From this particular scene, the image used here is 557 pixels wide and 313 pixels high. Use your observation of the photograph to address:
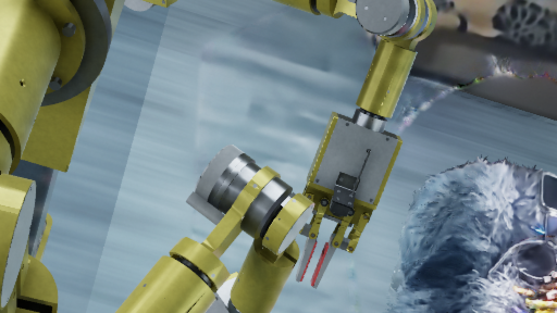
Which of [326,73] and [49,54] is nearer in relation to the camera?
[49,54]

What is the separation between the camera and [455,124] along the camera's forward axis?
318.8 cm

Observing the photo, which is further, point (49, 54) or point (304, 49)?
point (304, 49)

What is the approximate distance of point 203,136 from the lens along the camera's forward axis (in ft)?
9.57

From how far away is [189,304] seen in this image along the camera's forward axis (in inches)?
48.42

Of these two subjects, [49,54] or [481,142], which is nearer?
[49,54]

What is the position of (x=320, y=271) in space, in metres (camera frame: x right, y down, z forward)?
(0.053, 0.145, 1.672)

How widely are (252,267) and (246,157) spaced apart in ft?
0.37

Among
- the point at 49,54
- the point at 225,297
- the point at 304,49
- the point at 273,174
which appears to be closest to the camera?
the point at 49,54

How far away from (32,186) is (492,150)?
2.34 m

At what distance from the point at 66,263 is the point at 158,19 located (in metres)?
0.77

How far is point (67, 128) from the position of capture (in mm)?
1206

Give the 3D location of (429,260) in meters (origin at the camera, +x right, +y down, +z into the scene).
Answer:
(0.231, 0.159, 2.036)

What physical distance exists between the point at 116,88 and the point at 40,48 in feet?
6.29

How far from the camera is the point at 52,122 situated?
1202mm

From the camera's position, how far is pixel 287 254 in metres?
1.32

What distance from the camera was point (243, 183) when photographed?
127.5 cm

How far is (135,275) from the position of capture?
2.61m

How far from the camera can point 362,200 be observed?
5.402 ft

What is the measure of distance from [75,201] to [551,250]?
3.610ft

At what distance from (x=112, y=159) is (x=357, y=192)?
1.23 meters

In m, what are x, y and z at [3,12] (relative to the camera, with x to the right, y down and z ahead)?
(-0.210, -0.110, 1.014)

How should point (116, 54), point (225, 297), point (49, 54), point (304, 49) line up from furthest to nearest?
point (304, 49), point (116, 54), point (225, 297), point (49, 54)
